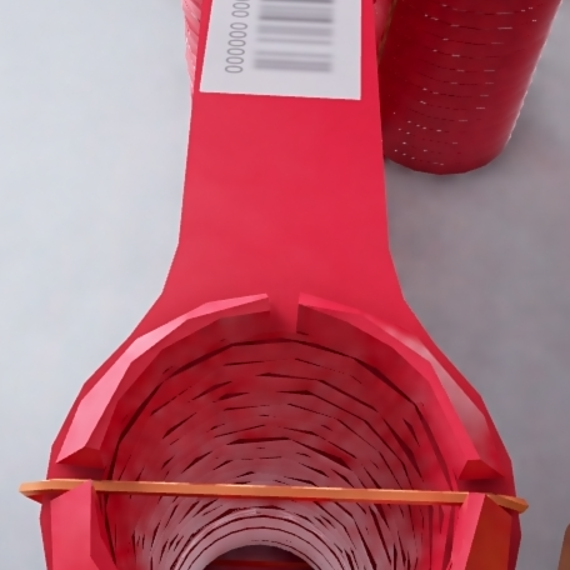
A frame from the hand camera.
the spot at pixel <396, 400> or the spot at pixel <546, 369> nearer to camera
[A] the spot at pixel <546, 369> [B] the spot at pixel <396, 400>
[B]

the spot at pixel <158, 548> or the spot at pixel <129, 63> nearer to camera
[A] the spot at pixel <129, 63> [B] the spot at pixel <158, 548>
[B]

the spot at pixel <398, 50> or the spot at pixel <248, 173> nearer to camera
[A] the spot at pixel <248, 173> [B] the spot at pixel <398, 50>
[A]

